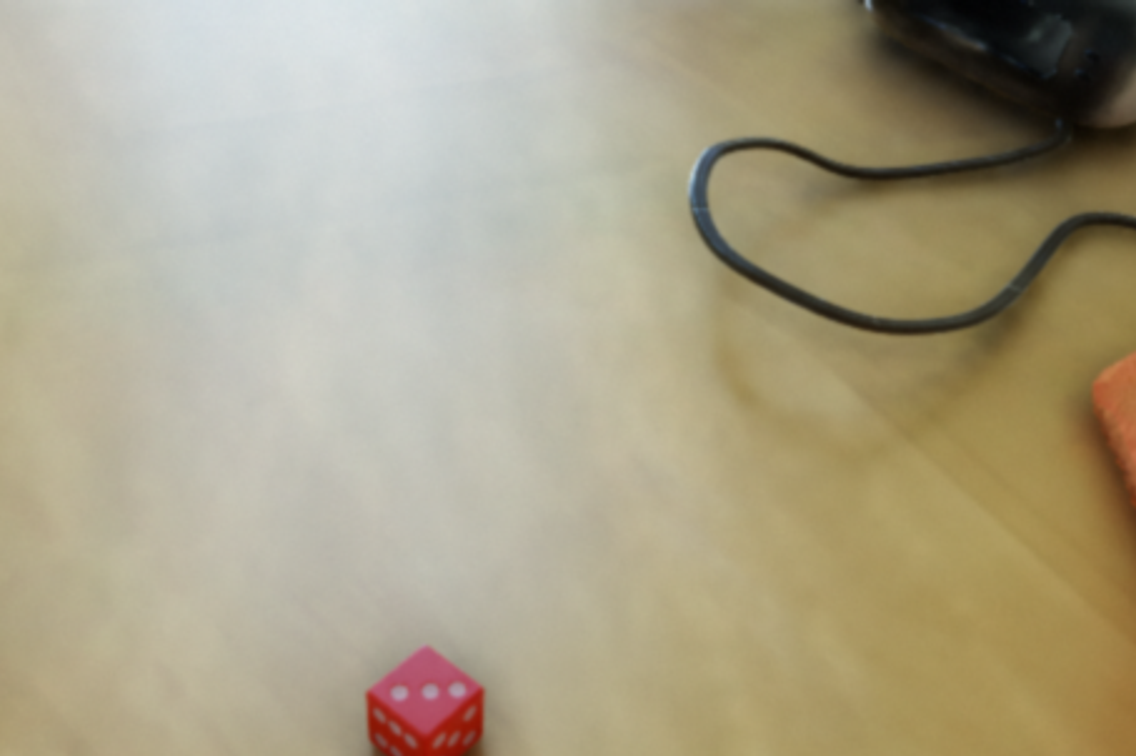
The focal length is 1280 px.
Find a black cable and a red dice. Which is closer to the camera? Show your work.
Black cable: pixel (724, 251), depth ≈ 30.9 cm
Red dice: pixel (444, 714), depth ≈ 21.8 cm
Compare the depths: 21.8 < 30.9
Answer: red dice
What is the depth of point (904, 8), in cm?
44.3
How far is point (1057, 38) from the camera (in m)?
0.411
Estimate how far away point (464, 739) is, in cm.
22.7
